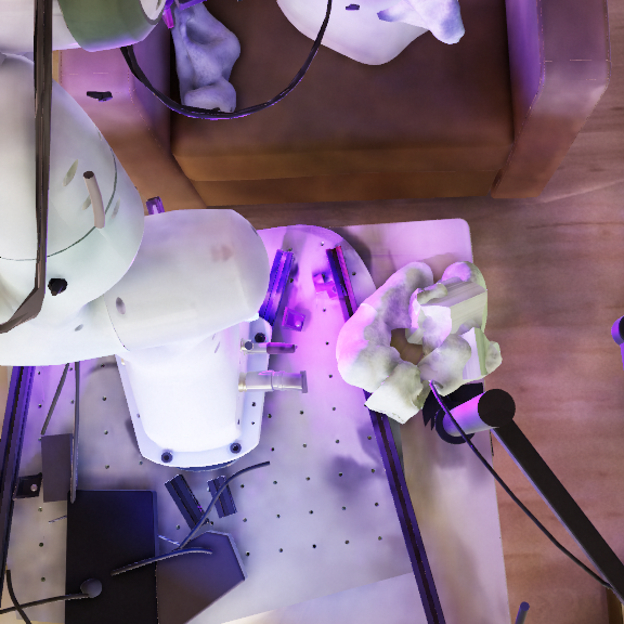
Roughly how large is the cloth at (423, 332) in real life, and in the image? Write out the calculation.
Actual span ≈ 20.0 cm
Endpoints: (344, 379), (487, 296)
Apparent span = sqrt((487 - 344)^2 + (379 - 296)^2) = 165 px
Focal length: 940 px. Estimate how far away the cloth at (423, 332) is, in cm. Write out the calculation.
Distance from the camera = focal length * actual span / apparent span = 940 * 20.0 / 165 = 113.9 cm
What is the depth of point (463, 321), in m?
1.128
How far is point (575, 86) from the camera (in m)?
1.325
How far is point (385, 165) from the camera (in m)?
1.635
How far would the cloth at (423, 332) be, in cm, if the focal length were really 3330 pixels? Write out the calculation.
Distance from the camera = focal length * actual span / apparent span = 3330 * 20.0 / 165 = 403.6 cm
